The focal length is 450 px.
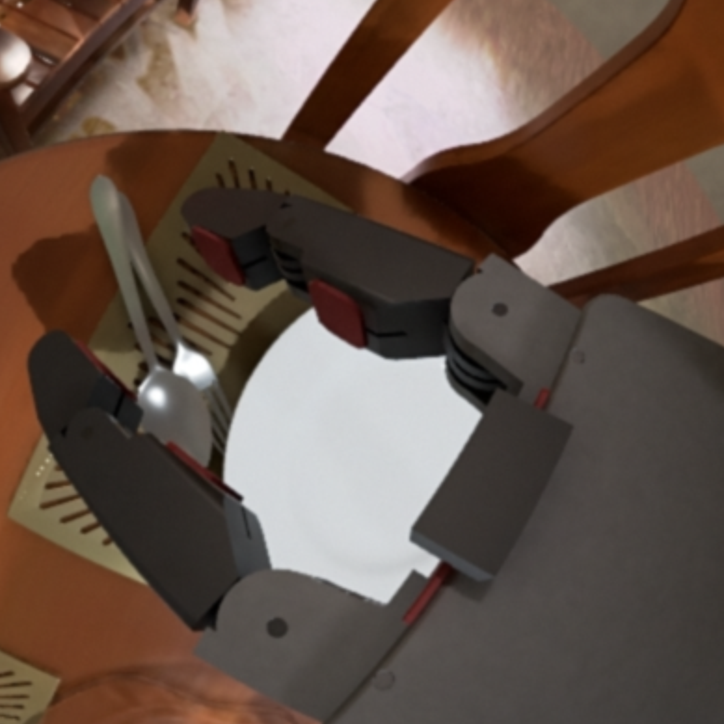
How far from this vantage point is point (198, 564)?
11.7 cm

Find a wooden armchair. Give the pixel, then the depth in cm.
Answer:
(21,53), 33.9 cm

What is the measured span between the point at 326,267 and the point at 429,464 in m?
0.220

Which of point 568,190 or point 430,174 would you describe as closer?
point 568,190

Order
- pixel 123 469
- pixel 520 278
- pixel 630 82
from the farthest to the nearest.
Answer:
pixel 630 82 > pixel 520 278 > pixel 123 469

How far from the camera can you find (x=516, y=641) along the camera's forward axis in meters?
0.099

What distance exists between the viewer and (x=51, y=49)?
0.516 m

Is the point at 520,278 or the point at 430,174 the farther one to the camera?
the point at 430,174

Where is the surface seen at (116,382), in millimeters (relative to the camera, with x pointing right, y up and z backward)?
(-101, -11, -169)

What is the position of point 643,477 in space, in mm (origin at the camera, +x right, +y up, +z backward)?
(83, -36, -114)

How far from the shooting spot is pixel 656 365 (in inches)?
5.14

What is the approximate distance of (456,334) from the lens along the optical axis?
0.152 m

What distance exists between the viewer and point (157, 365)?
9.69 inches

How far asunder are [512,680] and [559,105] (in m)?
0.337

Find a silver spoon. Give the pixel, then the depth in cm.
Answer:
(162,402), 25.7 cm

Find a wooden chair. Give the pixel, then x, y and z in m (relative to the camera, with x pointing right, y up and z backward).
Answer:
(721, 49), at (0.227, 0.168, -0.164)

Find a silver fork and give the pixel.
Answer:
(188, 369)

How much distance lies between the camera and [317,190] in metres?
0.308

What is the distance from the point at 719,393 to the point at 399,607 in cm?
12.1

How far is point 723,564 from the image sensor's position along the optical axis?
0.096 metres

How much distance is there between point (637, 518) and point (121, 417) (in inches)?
7.52
